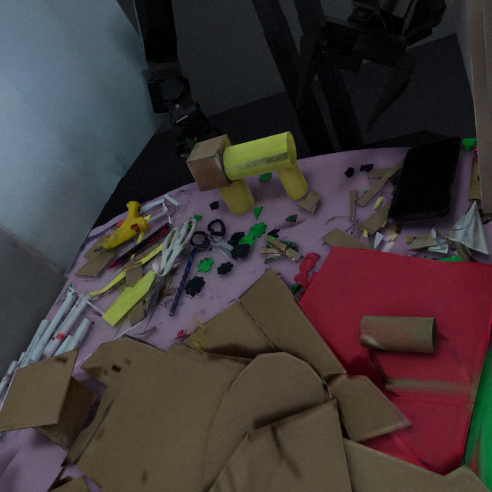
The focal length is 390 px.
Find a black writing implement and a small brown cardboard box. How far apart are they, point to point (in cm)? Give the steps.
Black writing implement: pixel (130, 253), depth ≈ 77.5 cm
Small brown cardboard box: pixel (67, 413), depth ≈ 52.2 cm
Gap across the image ≈ 21.1 cm
Depth gap = 77.5 - 52.2 = 25.3 cm
Straight-line distance = √(gap across the image² + depth gap²) = √(21.1² + 25.3²) = 32.9 cm
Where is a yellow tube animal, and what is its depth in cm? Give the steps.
Pixel: (205, 161)
Opposite edges: (193, 177), (299, 169)
Apparent size = √((299 - 193)² + (177 - 169)²) = 106 px
True size ≈ 18.2 cm
Depth = focal length · true size / apparent size = 390 · 18.2 / 106 = 67.0 cm
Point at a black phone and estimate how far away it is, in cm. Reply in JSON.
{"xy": [425, 162], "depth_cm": 56.4}
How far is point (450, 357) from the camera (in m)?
0.38
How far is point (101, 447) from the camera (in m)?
0.50
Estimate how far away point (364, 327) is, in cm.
40.4
